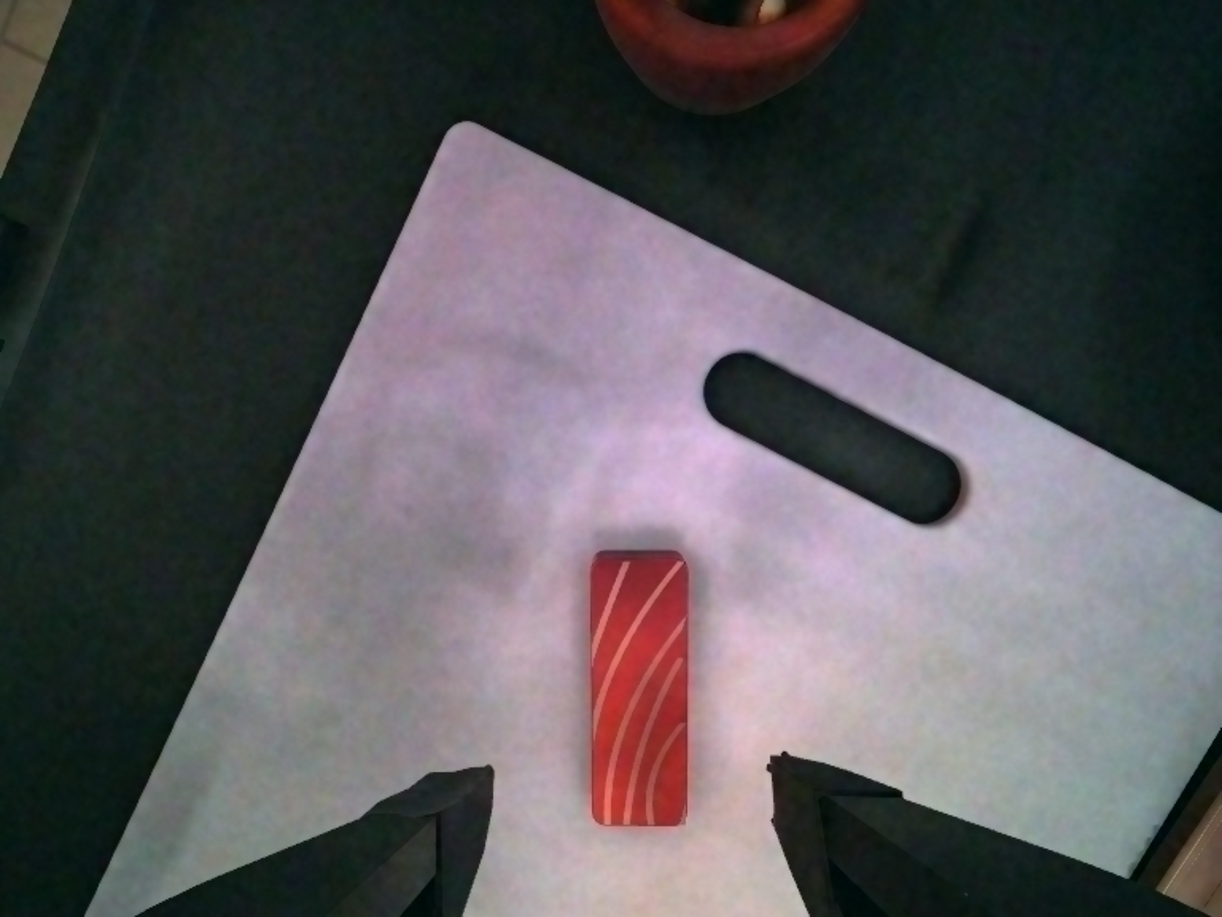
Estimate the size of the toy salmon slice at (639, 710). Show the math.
Real size ≈ 7.7 cm
Edges: (639, 549), (639, 826)
Size in the image = 826 - 549 = 277 px
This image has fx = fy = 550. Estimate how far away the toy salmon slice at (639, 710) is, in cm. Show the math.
Distance from the camera = focal length * real size / size in the image = 550 * 7.7 / 277 = 15.3 cm
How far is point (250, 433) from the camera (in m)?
0.166
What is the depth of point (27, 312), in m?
0.166
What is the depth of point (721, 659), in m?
0.161
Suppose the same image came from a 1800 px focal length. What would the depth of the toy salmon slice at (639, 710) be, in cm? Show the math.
Distance from the camera = focal length * real size / size in the image = 1800 * 7.7 / 277 = 50.0 cm
